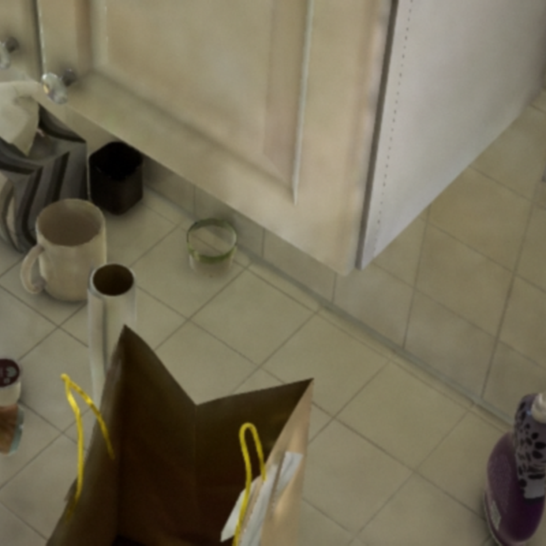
<question>need width of the black container near column 116, row 175
Use m.</question>
<answer>0.07</answer>
<question>What's nearer the camera in this picture, the mug near column 58, row 224 or the purple dish soap bottle?</question>
<answer>purple dish soap bottle</answer>
